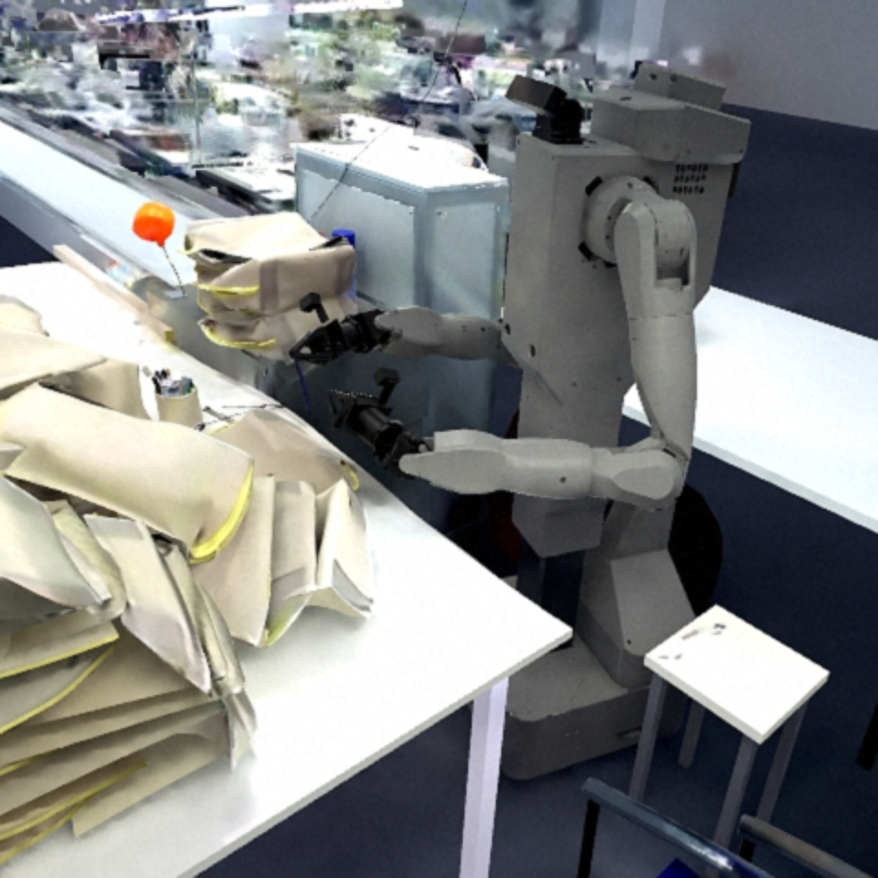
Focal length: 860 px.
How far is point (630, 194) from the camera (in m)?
1.50
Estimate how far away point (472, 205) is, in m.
2.30
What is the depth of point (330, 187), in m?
2.48
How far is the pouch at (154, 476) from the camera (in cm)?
124.9
